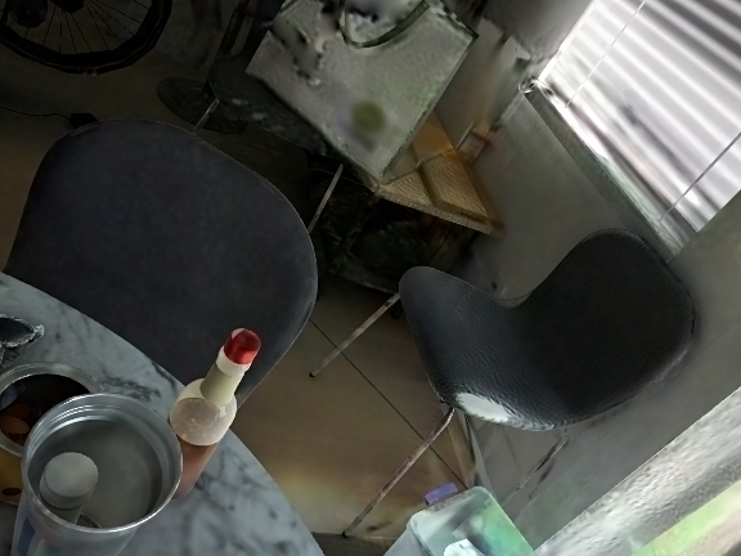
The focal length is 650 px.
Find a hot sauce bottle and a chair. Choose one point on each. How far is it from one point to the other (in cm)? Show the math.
Hot sauce bottle: pixel (201, 415), depth: about 47.1 cm
Chair: pixel (605, 323), depth: about 146.2 cm
Difference across the image: about 66.5 cm
Depth difference = 146.2 - 47.1 = 99.1 cm
Total distance = sqrt(difference across the image^2 + depth difference^2) = sqrt(66.5^2 + 99.1^2) = 119.3 cm
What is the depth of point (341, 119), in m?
1.767
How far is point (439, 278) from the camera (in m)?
1.591
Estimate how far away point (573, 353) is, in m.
1.499
